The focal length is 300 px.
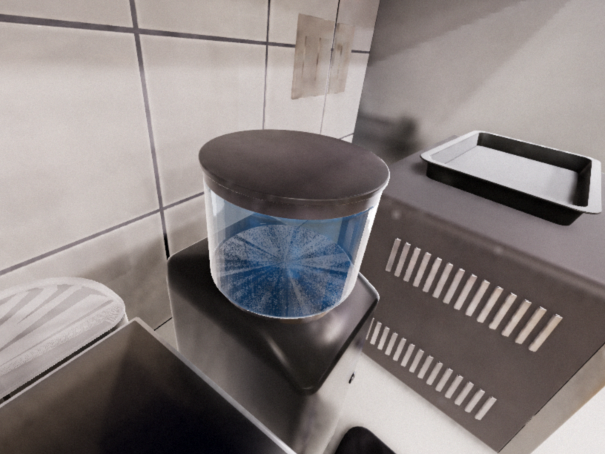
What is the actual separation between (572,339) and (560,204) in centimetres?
13.3

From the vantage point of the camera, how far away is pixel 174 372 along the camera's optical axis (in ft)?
0.388

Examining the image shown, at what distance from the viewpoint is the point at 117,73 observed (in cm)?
28.5

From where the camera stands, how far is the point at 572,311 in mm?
263

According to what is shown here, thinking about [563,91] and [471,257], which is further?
[563,91]

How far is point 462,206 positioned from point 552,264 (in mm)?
103

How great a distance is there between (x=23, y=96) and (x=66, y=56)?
4.8 cm

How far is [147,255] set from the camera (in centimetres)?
40.3

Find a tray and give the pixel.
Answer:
[498, 161]

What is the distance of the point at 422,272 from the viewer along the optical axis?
0.342 m

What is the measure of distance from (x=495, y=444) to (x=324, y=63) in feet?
2.062

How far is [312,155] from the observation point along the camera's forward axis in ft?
0.618

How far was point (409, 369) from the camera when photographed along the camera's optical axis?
0.406 m

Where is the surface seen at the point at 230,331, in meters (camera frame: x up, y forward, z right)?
(-0.071, 0.207, -0.049)

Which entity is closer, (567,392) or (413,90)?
(567,392)

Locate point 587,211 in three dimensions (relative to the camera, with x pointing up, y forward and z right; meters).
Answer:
(0.016, 0.303, 0.287)

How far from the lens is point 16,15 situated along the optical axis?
0.214 meters
